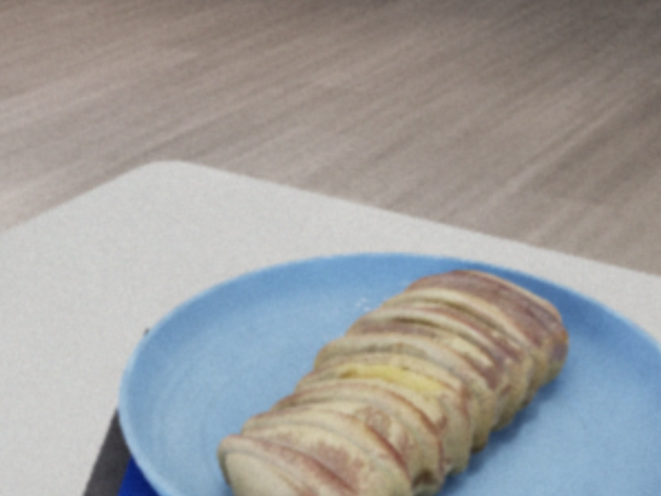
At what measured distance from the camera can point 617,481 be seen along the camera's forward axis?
0.347 metres

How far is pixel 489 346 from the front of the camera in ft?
1.171

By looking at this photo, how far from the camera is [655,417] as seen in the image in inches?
14.61

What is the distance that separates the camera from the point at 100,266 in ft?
2.219

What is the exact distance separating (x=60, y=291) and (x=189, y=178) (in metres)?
0.197

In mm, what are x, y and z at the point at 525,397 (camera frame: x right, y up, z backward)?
(67, -53, -372)

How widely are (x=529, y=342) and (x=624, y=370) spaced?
0.163 ft

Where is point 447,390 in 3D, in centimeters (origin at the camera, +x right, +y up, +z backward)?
(3.7, -4.5, -33.2)

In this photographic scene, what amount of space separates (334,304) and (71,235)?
1.090 feet

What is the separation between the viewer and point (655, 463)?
0.350m

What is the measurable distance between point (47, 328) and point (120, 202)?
18.8cm

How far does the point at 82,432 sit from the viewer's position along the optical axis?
50.9 cm

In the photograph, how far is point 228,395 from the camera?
15.42 inches

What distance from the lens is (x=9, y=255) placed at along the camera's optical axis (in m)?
0.691
